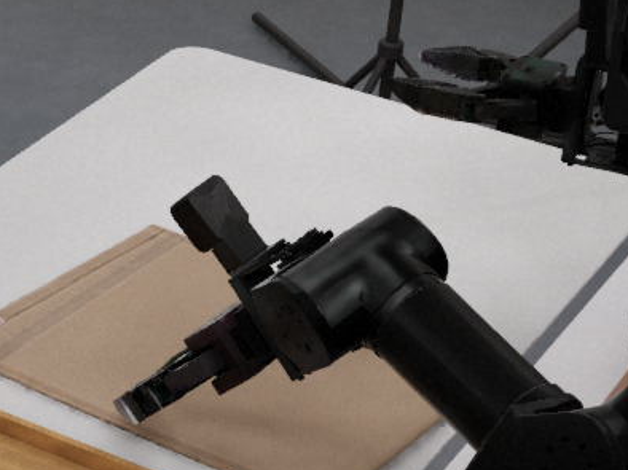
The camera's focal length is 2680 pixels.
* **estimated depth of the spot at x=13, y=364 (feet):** 8
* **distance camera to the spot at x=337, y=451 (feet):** 8
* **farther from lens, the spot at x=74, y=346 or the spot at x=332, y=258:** spot at x=74, y=346
